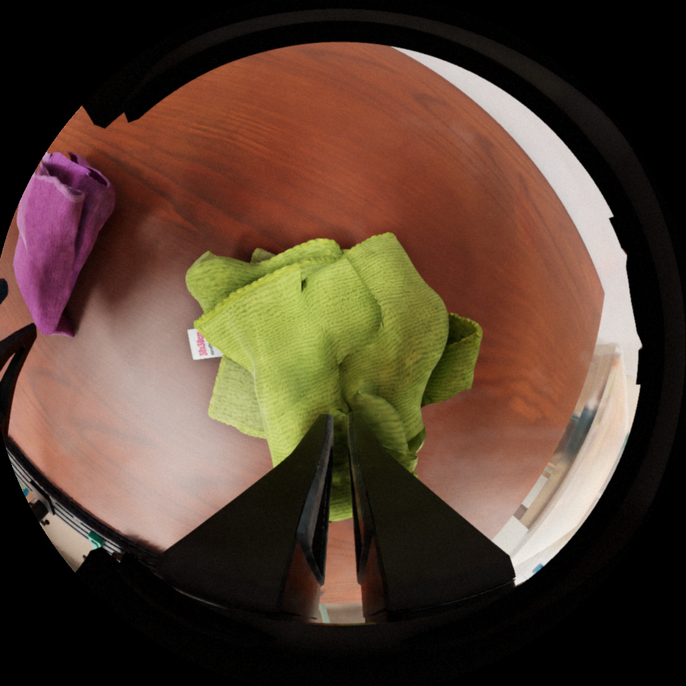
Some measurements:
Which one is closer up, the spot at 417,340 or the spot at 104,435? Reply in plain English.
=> Looks like the spot at 417,340.
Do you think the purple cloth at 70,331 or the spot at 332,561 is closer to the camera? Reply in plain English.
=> The closer one is the purple cloth at 70,331.
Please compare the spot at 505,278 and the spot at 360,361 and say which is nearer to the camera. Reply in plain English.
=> The closer one is the spot at 360,361.
